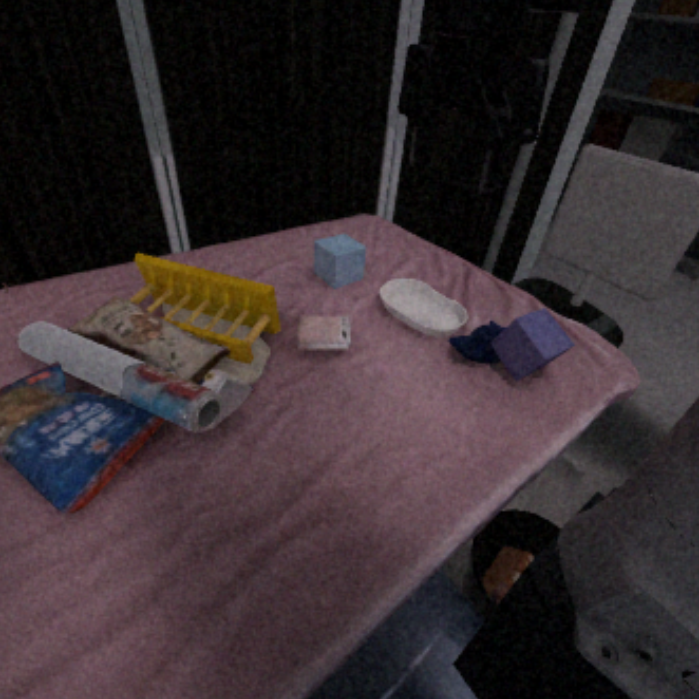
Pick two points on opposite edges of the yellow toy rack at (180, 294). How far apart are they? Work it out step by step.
True span ≈ 22.3 cm
Edge pixels: (135, 293), (280, 330)
Span in pixels = √((280 - 135)² + (330 - 293)²) = 150 px
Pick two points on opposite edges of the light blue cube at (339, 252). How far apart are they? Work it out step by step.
True span ≈ 10.3 cm
Edge pixels: (339, 234), (339, 287)
Span in pixels = 287 - 234 = 53 px
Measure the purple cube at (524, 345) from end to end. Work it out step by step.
True span ≈ 9.6 cm
Edge pixels: (502, 362), (557, 323)
Span in pixels = √((557 - 502)² + (362 - 323)²) = 67 px
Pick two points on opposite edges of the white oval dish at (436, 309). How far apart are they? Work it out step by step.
True span ≈ 16.1 cm
Edge pixels: (383, 285), (458, 328)
Span in pixels = √((458 - 383)² + (328 - 285)²) = 86 px
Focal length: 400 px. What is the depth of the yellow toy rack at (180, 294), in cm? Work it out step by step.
Depth = focal length × true span / span in pixels = 400 × 22.3 / 150 = 59.5 cm
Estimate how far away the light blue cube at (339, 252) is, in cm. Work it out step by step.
Depth = focal length × true span / span in pixels = 400 × 10.3 / 53 = 77.7 cm
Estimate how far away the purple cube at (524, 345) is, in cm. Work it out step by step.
Depth = focal length × true span / span in pixels = 400 × 9.6 / 67 = 57.3 cm
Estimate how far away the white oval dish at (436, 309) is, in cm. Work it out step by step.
Depth = focal length × true span / span in pixels = 400 × 16.1 / 86 = 74.9 cm
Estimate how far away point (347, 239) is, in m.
0.764
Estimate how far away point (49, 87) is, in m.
0.812
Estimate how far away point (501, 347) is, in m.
0.603
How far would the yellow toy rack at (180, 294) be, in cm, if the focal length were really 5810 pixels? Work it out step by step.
Depth = focal length × true span / span in pixels = 5810 × 22.3 / 150 = 863.8 cm
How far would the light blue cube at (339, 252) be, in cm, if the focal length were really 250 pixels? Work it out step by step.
Depth = focal length × true span / span in pixels = 250 × 10.3 / 53 = 48.6 cm
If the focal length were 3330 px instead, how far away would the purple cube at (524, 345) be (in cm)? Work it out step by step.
Depth = focal length × true span / span in pixels = 3330 × 9.6 / 67 = 477.1 cm
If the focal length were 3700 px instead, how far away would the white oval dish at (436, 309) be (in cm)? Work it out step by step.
Depth = focal length × true span / span in pixels = 3700 × 16.1 / 86 = 692.7 cm
